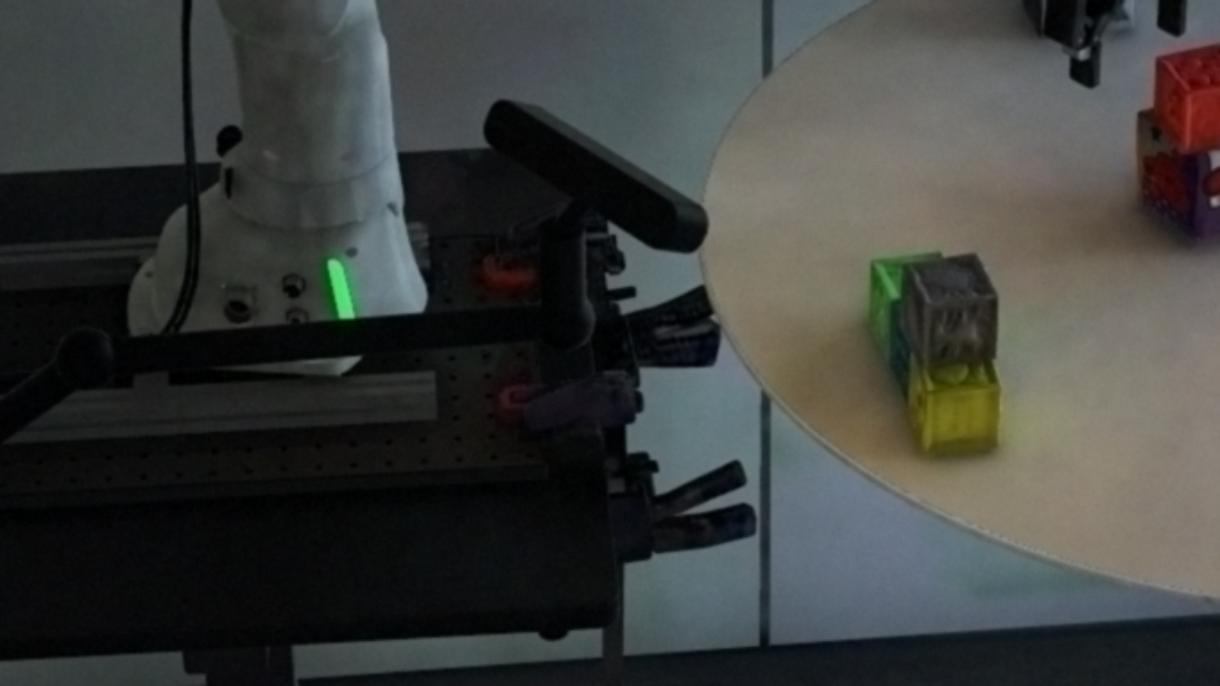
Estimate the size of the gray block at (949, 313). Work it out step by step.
True span ≈ 7.5 cm
Endpoints: (941, 258), (957, 364)
Span in the image = sqrt((957 - 941)^2 + (364 - 258)^2) = 107 px
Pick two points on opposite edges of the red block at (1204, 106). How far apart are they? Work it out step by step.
True span ≈ 7.6 cm
Endpoints: (1192, 48), (1214, 148)
Span in the image = sqrt((1214 - 1192)^2 + (148 - 48)^2) = 102 px
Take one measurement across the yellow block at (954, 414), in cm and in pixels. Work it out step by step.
True span ≈ 6.2 cm
Endpoints: (954, 365), (954, 453)
Span in the image = 453 - 365 = 88 px
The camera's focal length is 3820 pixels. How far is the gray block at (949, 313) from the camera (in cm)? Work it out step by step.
Distance from the camera = focal length * true span / span in the image = 3820 * 7.5 / 107 = 267.8 cm
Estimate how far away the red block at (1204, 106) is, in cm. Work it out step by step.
Distance from the camera = focal length * true span / span in the image = 3820 * 7.6 / 102 = 284.6 cm
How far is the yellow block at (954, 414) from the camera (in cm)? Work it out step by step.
Distance from the camera = focal length * true span / span in the image = 3820 * 6.2 / 88 = 269.1 cm
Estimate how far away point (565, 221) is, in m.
2.26
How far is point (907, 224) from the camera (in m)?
2.88
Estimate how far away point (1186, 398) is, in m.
2.70
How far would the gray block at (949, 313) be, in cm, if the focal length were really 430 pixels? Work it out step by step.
Distance from the camera = focal length * true span / span in the image = 430 * 7.5 / 107 = 30.1 cm
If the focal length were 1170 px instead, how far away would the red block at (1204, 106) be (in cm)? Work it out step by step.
Distance from the camera = focal length * true span / span in the image = 1170 * 7.6 / 102 = 87.2 cm
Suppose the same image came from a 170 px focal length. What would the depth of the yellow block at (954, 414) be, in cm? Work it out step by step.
Distance from the camera = focal length * true span / span in the image = 170 * 6.2 / 88 = 12.0 cm
